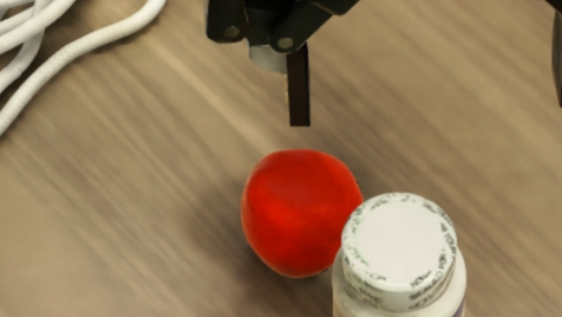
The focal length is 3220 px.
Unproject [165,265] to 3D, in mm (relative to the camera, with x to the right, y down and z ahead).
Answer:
(-42, 39, 1182)

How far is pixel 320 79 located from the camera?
1223mm

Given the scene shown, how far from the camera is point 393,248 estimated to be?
108.6 centimetres

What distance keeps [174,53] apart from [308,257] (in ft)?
0.396

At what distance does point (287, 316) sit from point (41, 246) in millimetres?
96

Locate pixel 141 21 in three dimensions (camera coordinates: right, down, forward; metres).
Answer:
(-0.054, -0.052, 1.232)

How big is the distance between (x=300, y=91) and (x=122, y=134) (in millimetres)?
163

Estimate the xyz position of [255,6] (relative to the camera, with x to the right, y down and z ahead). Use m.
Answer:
(-0.008, -0.049, 1.042)

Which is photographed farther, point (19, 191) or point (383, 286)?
point (19, 191)

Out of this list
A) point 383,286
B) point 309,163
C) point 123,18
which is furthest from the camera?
point 123,18

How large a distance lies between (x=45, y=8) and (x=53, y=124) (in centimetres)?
4.4

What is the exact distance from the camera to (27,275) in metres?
1.181

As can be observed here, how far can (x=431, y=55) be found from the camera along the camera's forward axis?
1.228m

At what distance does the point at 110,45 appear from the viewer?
1.234m

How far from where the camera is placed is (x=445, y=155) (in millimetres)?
1204

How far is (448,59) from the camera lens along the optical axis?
122.7cm

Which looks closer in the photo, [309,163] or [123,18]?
[309,163]

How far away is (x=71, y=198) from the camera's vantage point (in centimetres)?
119.8

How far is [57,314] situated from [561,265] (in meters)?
0.185

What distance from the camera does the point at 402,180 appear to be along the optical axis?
1.199 meters

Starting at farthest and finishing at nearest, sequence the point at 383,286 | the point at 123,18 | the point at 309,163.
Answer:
the point at 123,18
the point at 309,163
the point at 383,286

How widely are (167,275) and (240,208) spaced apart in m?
0.039
